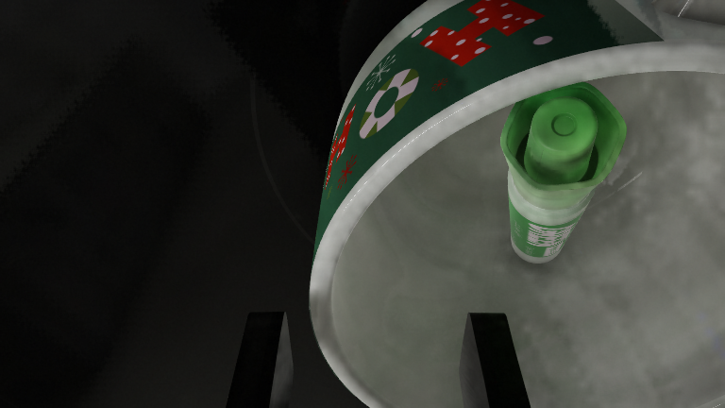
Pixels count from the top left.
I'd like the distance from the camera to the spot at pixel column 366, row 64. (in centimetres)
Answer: 14.1 cm
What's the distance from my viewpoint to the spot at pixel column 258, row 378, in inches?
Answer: 3.8 in
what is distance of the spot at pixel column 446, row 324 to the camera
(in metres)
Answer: 0.180 m
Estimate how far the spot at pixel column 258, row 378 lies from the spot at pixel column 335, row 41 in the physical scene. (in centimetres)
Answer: 11.4 cm
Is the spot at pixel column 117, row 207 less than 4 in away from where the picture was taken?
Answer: no
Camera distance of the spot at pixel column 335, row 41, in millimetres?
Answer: 174 mm
